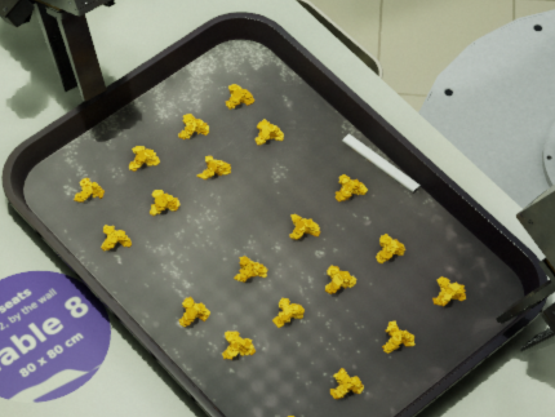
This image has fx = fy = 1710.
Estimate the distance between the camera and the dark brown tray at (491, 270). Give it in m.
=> Roughly 1.45 meters from the viewpoint.
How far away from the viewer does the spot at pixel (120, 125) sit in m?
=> Somewhere near 1.52 meters.
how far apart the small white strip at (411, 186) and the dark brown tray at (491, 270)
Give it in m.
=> Looks like 0.10 meters.
